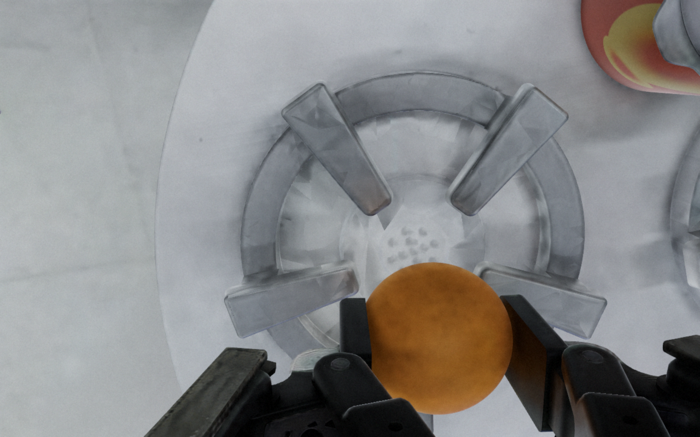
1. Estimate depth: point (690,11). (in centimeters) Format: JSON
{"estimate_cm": 16.0}
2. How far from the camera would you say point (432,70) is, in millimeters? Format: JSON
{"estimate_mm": 208}
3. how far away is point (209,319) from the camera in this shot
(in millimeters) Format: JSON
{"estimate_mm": 230}
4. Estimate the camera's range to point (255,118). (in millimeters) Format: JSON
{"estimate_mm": 210}
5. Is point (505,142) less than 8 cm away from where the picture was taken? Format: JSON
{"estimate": false}
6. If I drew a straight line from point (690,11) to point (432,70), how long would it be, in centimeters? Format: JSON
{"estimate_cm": 8.2}
